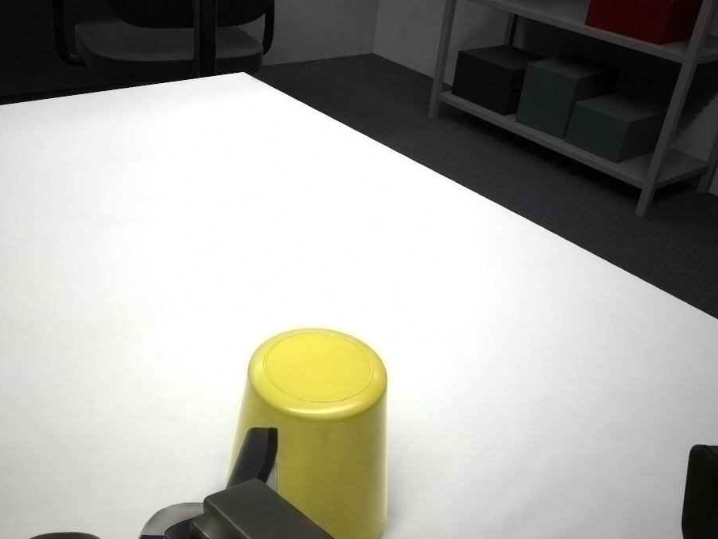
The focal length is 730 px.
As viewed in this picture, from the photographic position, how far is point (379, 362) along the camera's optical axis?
311 mm

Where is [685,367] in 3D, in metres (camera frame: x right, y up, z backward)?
(0.207, -0.062, -0.476)

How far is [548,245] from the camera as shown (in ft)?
1.960

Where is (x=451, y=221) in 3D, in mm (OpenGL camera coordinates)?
(77, 41, -617)

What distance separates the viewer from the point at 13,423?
1.213 feet

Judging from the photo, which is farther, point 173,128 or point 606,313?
point 173,128

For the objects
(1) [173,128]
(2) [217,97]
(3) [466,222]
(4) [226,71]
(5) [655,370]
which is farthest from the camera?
(4) [226,71]

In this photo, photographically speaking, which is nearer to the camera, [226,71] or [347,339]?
[347,339]

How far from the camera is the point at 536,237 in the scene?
60.8 cm

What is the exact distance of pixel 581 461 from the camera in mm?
394

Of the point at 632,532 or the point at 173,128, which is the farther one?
the point at 173,128

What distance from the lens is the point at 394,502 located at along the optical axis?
0.357 metres

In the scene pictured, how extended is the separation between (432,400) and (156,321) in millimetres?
176

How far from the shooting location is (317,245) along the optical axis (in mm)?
557

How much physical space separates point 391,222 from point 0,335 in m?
0.307

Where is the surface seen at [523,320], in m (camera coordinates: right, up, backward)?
(0.111, -0.034, -0.501)

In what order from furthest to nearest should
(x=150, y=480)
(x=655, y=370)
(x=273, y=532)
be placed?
(x=655, y=370) → (x=150, y=480) → (x=273, y=532)

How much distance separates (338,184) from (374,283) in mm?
165

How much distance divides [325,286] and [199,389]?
0.133 metres

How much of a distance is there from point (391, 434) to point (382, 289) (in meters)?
0.141

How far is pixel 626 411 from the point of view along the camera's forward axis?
0.432 m

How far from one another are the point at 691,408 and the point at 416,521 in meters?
0.195

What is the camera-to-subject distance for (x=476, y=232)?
60.4 centimetres
